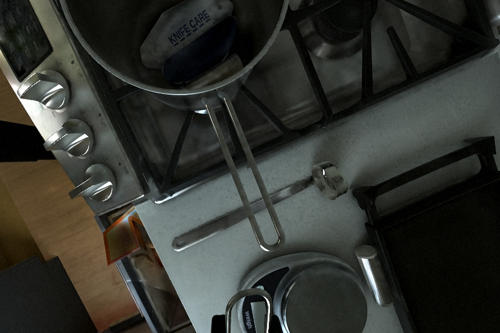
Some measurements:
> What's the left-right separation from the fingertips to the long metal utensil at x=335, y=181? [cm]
right: 13.4 centimetres
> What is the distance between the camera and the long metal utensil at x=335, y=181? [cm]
about 25.4 centimetres
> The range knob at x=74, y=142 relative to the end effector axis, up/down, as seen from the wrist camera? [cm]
up: 9.2 centimetres
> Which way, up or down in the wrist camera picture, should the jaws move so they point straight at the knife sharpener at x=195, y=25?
up
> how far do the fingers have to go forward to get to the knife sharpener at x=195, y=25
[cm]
about 15.8 centimetres
